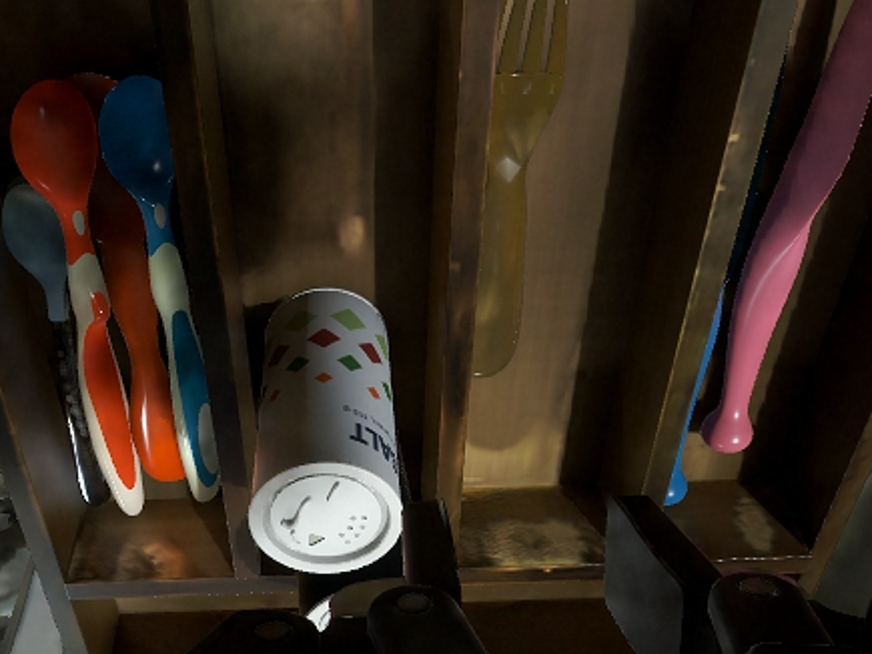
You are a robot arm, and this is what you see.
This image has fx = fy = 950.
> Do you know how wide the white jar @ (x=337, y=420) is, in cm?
3.9 cm
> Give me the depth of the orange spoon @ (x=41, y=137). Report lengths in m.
0.251 m
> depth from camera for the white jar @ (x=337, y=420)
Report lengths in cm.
26.0 cm
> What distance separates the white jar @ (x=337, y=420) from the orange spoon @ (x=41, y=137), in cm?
10.8 cm
